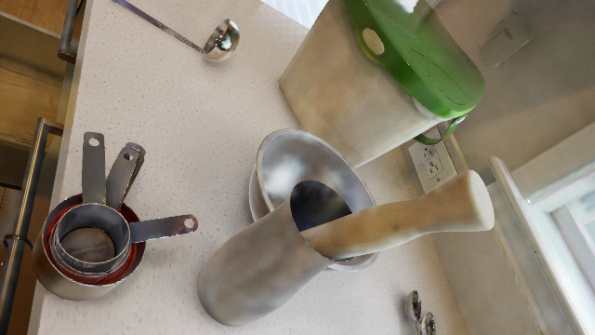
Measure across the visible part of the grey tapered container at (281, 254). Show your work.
Physical span ≈ 17.3 cm
Opposite edges: (208, 313), (346, 203)
Span in the image = √((346 - 208)² + (313 - 203)²) = 176 px
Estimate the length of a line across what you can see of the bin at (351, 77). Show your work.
Physical span ≈ 26.5 cm
Opposite edges: (311, 27), (455, 130)
Span in the image = √((455 - 311)² + (130 - 27)²) = 177 px
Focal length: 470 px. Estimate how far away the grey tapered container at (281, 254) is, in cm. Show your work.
Distance from the camera = focal length · physical span / span in the image = 470 · 17.3 / 176 = 46.2 cm
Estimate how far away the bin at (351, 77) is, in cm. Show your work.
Distance from the camera = focal length · physical span / span in the image = 470 · 26.5 / 177 = 70.4 cm
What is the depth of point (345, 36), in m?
0.669
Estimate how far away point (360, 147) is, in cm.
70.5
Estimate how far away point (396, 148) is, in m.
0.952
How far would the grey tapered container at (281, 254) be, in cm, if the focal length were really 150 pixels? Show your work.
Distance from the camera = focal length · physical span / span in the image = 150 · 17.3 / 176 = 14.7 cm
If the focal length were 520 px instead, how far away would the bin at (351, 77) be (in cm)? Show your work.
Distance from the camera = focal length · physical span / span in the image = 520 · 26.5 / 177 = 77.9 cm
